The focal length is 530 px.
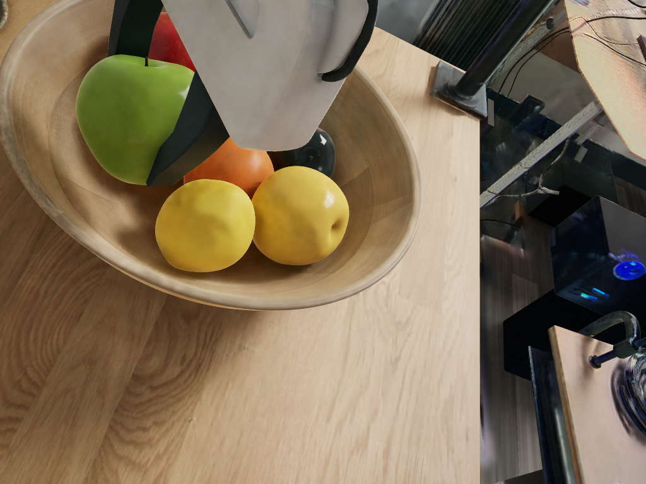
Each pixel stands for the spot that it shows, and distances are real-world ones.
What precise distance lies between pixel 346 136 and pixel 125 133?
0.256 metres

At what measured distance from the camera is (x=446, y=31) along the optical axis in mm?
1888

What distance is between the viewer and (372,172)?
0.484 metres

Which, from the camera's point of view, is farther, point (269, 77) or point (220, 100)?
point (220, 100)

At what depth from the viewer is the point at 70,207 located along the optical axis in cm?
34.5

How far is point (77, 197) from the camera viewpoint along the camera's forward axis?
1.215ft

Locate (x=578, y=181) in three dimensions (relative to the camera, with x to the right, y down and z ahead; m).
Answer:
(0.953, -0.227, 1.980)

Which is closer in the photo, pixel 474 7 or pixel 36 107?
pixel 36 107

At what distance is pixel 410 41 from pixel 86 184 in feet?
6.134

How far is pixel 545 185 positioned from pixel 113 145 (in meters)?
1.999

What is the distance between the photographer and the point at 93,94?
29.4 centimetres

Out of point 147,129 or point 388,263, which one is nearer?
point 147,129

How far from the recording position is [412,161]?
462mm

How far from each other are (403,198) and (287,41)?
264 mm

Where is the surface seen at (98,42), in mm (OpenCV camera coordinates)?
(-182, -162, 429)

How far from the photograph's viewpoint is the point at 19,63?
0.358m

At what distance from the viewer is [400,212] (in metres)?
0.436
